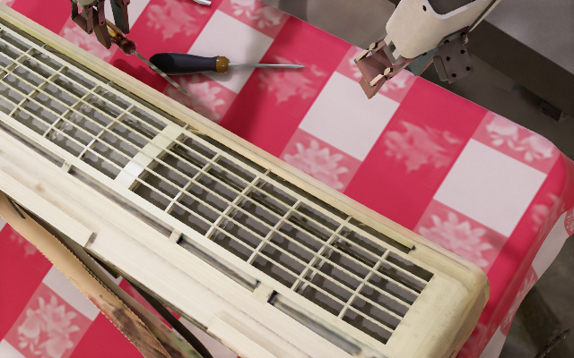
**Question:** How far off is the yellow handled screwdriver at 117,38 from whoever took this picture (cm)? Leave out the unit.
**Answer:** 113.1

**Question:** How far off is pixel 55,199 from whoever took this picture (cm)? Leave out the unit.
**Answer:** 84.6

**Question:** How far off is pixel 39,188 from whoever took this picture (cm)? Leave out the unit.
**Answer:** 85.3

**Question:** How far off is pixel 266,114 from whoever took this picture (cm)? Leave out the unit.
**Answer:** 112.6

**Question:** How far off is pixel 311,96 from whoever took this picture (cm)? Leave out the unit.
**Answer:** 111.7

